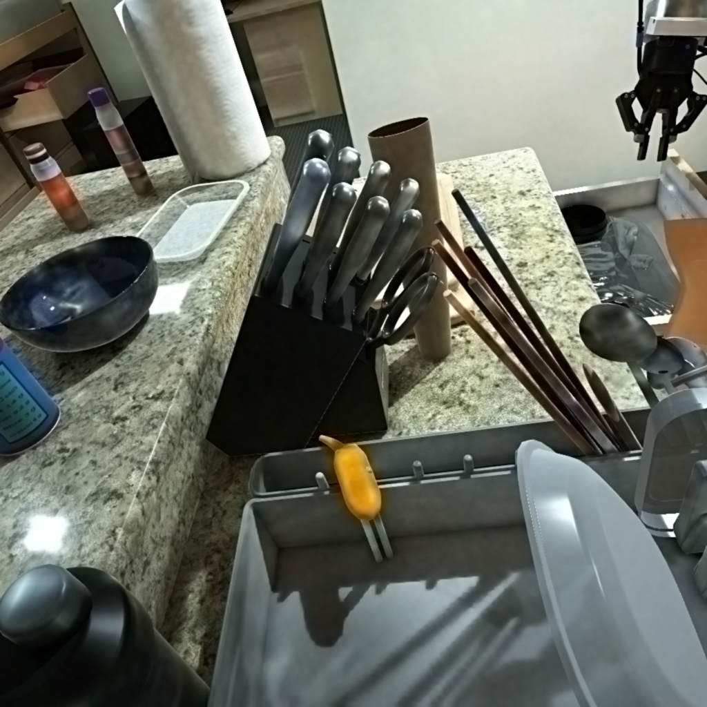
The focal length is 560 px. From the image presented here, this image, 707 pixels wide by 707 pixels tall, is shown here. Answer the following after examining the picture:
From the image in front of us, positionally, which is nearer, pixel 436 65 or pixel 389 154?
pixel 389 154

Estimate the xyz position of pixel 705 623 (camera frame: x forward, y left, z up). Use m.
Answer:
(0.403, -0.254, -0.195)

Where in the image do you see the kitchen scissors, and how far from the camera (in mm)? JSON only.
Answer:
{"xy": [431, 277], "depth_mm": 486}

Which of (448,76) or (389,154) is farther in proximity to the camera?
(448,76)

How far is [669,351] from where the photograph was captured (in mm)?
370

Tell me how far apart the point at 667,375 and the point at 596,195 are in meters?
0.777

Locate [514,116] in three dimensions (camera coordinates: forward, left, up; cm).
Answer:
(214.2, -61.5, 90.9)

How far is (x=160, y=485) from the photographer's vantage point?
51.9 cm

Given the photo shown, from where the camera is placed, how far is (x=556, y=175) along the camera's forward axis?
2.288 meters

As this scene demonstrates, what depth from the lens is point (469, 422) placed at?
60.9 cm

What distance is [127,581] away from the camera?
46.0cm

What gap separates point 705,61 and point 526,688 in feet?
7.604

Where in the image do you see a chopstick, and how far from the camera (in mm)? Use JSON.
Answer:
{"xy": [560, 359], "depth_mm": 421}

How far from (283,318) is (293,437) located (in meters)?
0.167

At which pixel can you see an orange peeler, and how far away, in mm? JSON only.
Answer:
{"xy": [361, 483], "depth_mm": 447}

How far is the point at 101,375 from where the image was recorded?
24.50 inches

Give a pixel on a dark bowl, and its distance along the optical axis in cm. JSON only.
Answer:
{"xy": [80, 277], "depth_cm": 74.1}

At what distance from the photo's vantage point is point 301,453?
510 mm

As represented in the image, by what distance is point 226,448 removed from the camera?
0.633 m

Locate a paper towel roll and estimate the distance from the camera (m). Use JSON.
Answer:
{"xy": [205, 98], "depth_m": 0.877}

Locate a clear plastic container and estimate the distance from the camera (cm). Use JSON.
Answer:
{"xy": [186, 230], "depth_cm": 84.8}

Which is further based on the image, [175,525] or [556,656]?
[175,525]

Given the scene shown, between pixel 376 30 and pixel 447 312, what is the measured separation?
1.712 meters
